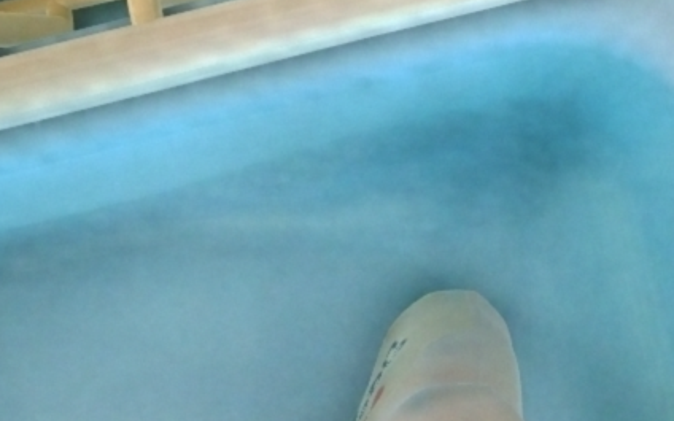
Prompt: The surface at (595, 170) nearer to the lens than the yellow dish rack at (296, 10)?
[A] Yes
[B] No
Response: [B] No

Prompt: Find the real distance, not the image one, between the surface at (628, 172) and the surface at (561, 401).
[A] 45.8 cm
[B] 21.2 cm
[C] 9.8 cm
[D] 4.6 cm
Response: [D] 4.6 cm

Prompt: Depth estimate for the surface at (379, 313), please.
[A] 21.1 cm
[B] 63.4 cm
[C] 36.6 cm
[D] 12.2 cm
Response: [A] 21.1 cm

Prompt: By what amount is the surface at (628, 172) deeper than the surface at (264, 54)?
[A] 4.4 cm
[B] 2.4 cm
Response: [A] 4.4 cm

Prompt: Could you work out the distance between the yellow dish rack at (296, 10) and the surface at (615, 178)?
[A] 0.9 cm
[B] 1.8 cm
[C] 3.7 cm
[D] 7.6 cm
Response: [D] 7.6 cm

